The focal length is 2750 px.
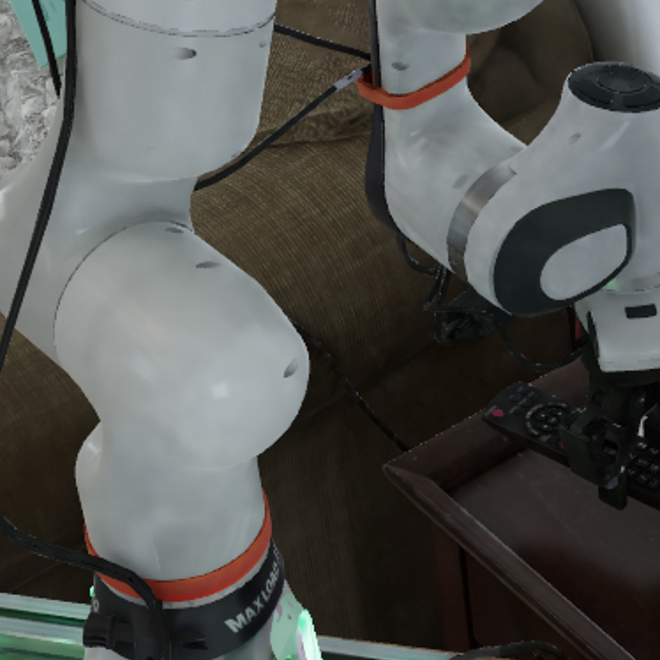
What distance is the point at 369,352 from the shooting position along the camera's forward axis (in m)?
2.327

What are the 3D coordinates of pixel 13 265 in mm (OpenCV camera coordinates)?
(-182, -37, 1589)

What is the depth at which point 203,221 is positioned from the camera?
2.293 metres

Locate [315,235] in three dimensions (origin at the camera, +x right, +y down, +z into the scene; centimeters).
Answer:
(-1.2, -7.8, 229.0)

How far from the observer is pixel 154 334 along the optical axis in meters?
1.510

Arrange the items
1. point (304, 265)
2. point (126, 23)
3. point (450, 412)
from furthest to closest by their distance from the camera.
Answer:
point (450, 412) > point (304, 265) > point (126, 23)

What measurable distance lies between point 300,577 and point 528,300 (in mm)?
802

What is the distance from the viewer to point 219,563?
166.5cm

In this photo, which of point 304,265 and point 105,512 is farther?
point 304,265

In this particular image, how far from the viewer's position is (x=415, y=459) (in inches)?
82.48

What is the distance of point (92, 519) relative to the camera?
166.2 cm

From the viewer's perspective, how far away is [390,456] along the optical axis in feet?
8.175

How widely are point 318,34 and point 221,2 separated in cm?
87.3

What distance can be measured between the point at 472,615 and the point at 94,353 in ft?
2.235

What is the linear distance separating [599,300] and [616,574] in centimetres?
27.6

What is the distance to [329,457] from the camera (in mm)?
2443

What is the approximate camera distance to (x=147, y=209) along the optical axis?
1.580 meters

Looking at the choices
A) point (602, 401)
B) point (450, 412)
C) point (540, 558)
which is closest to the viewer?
point (602, 401)

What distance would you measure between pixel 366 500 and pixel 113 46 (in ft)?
3.559

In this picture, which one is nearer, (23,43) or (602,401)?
(602,401)

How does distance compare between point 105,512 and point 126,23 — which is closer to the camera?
point 126,23

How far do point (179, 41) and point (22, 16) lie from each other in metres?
0.974

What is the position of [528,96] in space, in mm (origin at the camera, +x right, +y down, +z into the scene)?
(173, -203, 2393)
